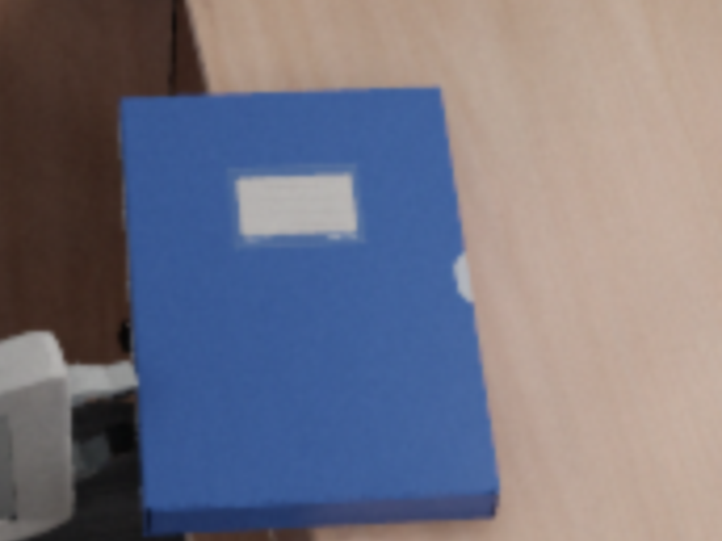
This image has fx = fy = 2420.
Prompt: Along the viewing direction, how far away is the blue folder at <363, 400>?
a. 11 feet b. 5 feet c. 7 feet d. 15 feet
Response: b

Prompt: At what distance from the camera does the surface at <102, 90> appear?
a. 4 feet b. 7 feet
Response: b

Prompt: What depth does the camera see the surface at <367, 475> at?
a. 5 feet b. 3 feet
Response: a

Prompt: What's the depth of the surface at <10, 136> in this frame?
a. 7 feet b. 5 feet
Response: a

